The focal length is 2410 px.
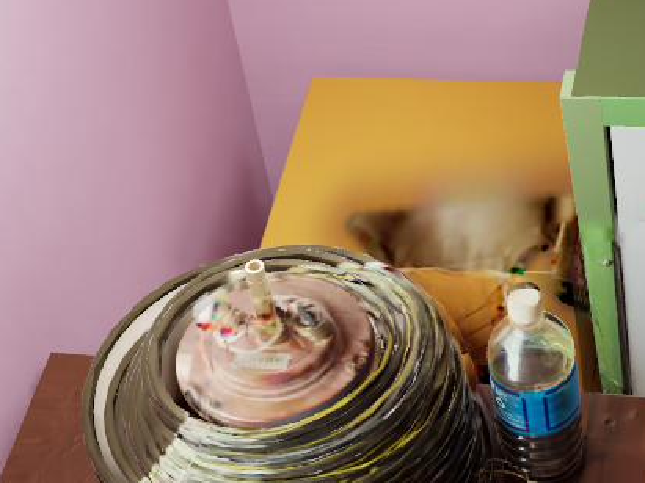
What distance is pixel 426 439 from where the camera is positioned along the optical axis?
7.051ft

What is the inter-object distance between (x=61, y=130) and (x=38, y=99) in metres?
0.077

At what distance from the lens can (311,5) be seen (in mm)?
3076

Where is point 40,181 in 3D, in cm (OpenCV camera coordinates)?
(-29.4, -6.3, 250.4)

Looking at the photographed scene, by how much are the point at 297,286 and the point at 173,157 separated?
70.1 cm

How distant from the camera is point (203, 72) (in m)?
3.018

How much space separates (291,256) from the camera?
2.280 metres

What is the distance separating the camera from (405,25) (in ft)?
10.059

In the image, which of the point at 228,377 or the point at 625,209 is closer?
the point at 228,377

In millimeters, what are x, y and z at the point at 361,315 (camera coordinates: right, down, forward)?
(36, 69, 2215)

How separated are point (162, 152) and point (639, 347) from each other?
0.611 m

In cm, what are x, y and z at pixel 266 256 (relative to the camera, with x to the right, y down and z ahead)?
(-5.4, 1.4, 228.3)

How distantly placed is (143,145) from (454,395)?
0.733 m

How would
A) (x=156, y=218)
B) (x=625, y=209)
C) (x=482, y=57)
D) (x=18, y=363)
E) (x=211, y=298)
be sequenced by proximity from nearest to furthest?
1. (x=211, y=298)
2. (x=18, y=363)
3. (x=625, y=209)
4. (x=156, y=218)
5. (x=482, y=57)

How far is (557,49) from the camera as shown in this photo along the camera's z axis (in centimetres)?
303.9

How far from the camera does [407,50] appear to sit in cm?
309.6

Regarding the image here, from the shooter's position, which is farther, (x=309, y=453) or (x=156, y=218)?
(x=156, y=218)

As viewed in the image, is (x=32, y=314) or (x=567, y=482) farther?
(x=32, y=314)

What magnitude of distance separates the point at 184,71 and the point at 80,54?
0.357 metres

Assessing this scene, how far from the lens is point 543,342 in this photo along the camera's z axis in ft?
7.148

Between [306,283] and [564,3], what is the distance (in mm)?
859

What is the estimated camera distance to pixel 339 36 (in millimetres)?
3104

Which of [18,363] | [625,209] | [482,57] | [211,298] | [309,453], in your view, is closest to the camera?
[309,453]
